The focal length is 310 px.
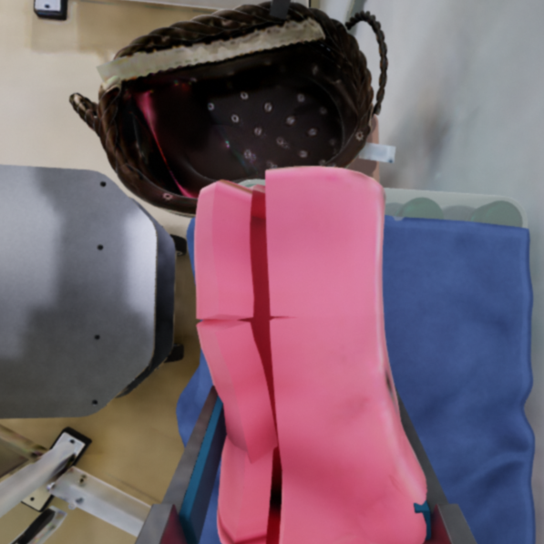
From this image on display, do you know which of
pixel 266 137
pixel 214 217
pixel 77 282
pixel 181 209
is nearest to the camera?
pixel 214 217

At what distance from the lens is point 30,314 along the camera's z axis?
697 mm

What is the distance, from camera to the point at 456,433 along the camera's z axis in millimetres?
192

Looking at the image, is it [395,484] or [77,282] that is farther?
[77,282]

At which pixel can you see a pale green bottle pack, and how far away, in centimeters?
(514, 211), 22.0 centimeters

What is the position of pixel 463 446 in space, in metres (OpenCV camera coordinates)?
(0.130, 0.118, 0.187)

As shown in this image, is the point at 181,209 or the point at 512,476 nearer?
the point at 512,476

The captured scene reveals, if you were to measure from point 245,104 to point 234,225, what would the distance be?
391mm

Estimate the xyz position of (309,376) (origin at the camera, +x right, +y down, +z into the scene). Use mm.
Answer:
(12, 33, 94)

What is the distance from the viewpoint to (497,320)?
203 millimetres

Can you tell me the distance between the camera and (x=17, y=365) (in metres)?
0.682

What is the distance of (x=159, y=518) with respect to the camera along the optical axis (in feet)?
0.244

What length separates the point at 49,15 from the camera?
1207 mm

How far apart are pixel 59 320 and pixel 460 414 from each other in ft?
2.515

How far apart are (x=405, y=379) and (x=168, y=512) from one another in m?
0.168

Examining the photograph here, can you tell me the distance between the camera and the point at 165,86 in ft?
1.350

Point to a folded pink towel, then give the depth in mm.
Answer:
(316, 296), 93 mm

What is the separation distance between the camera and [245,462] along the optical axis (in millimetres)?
105
